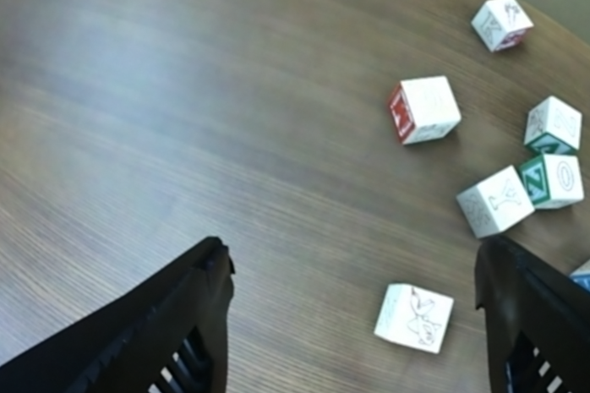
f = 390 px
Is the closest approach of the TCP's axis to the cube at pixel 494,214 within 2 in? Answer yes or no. No.
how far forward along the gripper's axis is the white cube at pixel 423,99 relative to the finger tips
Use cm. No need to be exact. 14 cm.
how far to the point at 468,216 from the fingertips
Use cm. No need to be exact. 16 cm.
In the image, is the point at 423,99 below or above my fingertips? Above.
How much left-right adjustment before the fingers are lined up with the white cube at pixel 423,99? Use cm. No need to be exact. Right by 4 cm.
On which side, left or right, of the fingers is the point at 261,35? Left.
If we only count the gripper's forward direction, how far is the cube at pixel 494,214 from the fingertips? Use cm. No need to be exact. 9 cm.
